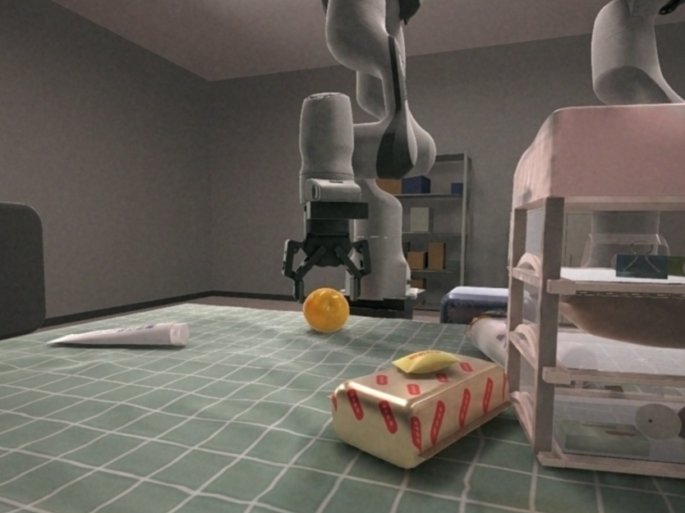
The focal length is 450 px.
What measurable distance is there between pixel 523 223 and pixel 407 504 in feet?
0.903

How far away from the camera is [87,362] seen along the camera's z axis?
0.556m

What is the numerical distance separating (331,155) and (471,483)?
527 mm

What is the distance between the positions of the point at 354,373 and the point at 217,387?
0.150m

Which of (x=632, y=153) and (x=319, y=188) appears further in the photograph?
(x=319, y=188)

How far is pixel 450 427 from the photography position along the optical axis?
32.3 cm

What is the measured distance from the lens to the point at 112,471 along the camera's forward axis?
0.975 ft

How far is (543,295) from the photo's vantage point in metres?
0.308

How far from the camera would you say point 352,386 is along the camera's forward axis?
13.15 inches

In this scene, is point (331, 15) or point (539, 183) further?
point (331, 15)

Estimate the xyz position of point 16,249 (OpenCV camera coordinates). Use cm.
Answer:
(-100.6, -2.1, 141.6)

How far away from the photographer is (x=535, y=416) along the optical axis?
1.025ft

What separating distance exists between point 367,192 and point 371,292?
222mm

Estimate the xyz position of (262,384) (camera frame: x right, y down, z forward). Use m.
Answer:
(-0.084, 0.136, 0.474)

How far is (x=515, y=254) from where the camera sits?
425 millimetres

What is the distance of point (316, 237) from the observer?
73.2cm

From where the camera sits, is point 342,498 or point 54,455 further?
point 54,455

